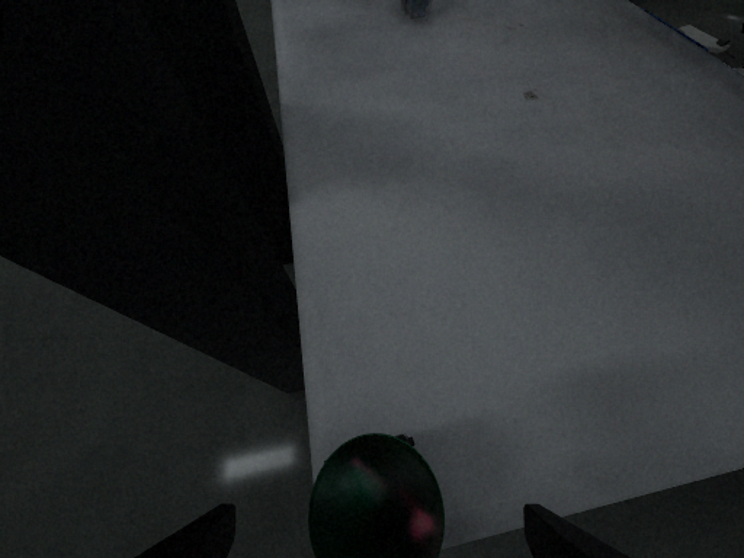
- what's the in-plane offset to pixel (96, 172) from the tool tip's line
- 17.4 centimetres left, then 14.7 centimetres up
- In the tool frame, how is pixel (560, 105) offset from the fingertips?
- 19.7 centimetres right, then 27.3 centimetres up, then 19.9 centimetres forward
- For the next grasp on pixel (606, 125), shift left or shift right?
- Right
